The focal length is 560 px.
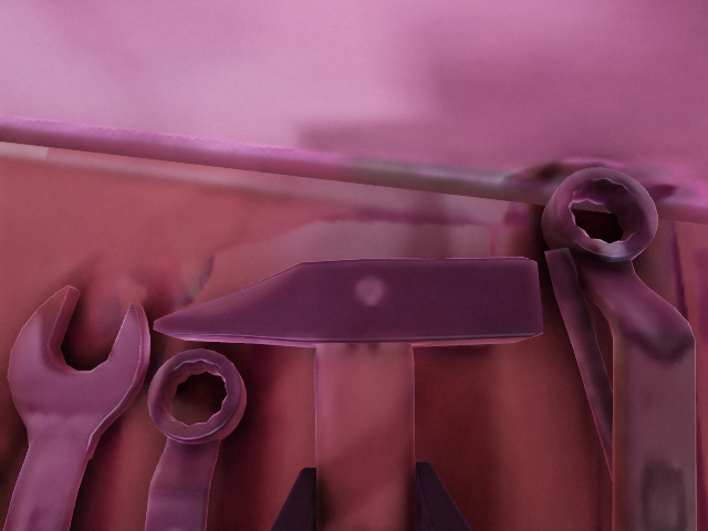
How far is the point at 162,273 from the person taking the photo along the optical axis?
0.172 metres

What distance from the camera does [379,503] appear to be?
117 mm

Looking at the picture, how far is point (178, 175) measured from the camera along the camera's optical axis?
0.592 feet

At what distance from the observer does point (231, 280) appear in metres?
0.171

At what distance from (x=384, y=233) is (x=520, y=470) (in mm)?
79

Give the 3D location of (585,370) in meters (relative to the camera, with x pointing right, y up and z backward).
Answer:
(0.062, -0.028, -0.151)

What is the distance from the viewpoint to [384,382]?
0.402ft

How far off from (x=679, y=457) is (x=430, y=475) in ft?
0.187

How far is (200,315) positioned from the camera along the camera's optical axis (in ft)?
0.406

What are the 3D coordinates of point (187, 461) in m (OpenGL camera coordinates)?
(-0.043, -0.051, -0.144)

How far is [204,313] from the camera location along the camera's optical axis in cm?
12.4

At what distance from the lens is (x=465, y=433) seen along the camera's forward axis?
159 mm

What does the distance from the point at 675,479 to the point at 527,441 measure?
4.1 centimetres

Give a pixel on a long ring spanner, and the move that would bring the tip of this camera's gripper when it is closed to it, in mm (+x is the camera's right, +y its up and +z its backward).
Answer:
(641, 349), offset (63, 31, 0)

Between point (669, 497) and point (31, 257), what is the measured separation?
0.604 ft

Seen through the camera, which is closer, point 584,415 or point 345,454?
point 345,454

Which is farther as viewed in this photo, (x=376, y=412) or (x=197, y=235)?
(x=197, y=235)

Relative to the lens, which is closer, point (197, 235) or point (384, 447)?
point (384, 447)
